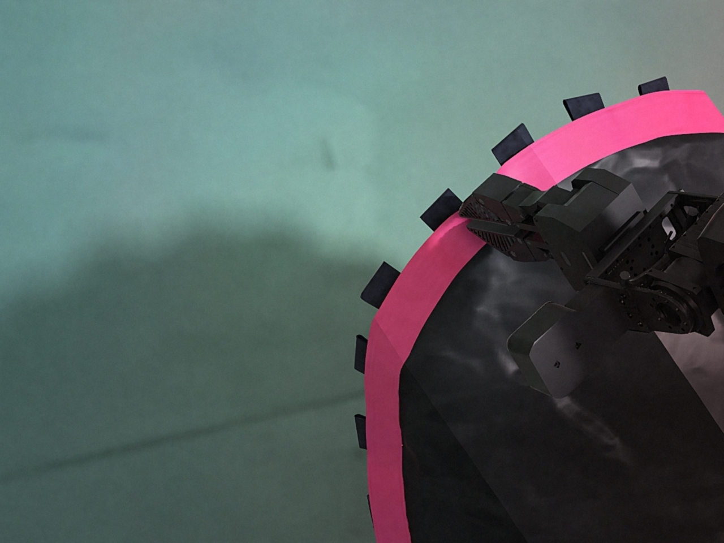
**At what distance from the camera does point (471, 409) appear, in m?**
1.19

**Less than 2 m between the lens and point (418, 460)?**
Yes.

**Could you work out the distance between point (17, 372) and point (471, 409), in m?**
0.82

**How far are point (236, 536) and point (217, 185) from each other, in m?**
0.44

